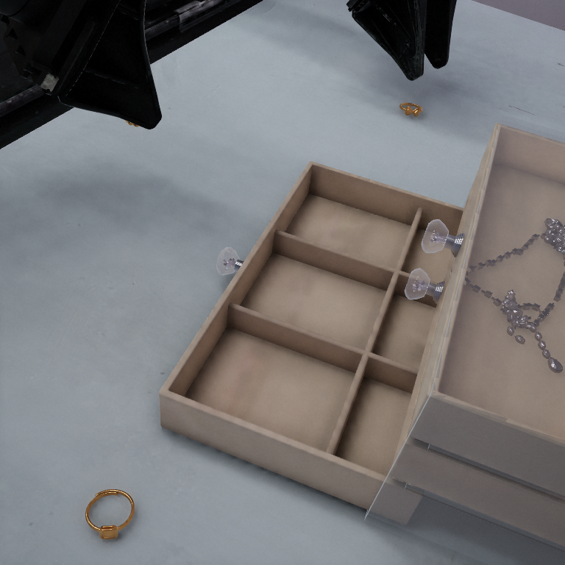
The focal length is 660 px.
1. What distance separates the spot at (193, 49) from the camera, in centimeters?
Maybe 63.6 cm.
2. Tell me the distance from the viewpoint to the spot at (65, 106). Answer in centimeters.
Depth: 56.8 cm.
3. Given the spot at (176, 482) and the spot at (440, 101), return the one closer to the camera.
The spot at (176, 482) is the nearer one.
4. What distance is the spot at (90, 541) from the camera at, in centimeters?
29.0 cm.
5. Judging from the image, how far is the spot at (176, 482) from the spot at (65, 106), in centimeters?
They're about 38.0 cm apart.
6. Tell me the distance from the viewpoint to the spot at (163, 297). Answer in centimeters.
40.0 cm, roughly.
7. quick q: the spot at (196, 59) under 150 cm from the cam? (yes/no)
yes
